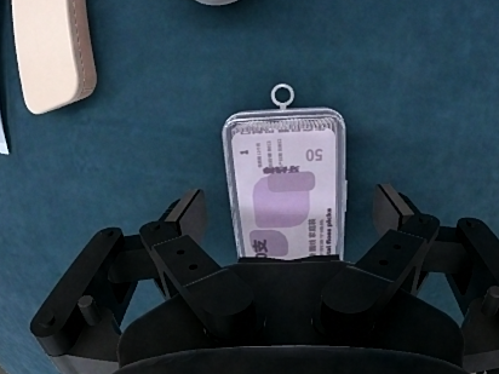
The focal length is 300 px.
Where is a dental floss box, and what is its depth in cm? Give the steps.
Pixel: (275, 179)
Endpoints: (226, 173), (345, 171)
Size in pixels = sqrt((345 - 226)**2 + (173 - 171)**2) = 119 px
True size ~ 5.7 cm
Depth = focal length * true size / size in pixels = 300 * 5.7 / 119 = 14.4 cm
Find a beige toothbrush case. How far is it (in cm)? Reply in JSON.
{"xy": [81, 32], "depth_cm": 13.3}
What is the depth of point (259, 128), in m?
0.144
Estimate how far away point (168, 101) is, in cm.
15.9
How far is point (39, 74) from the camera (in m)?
0.129
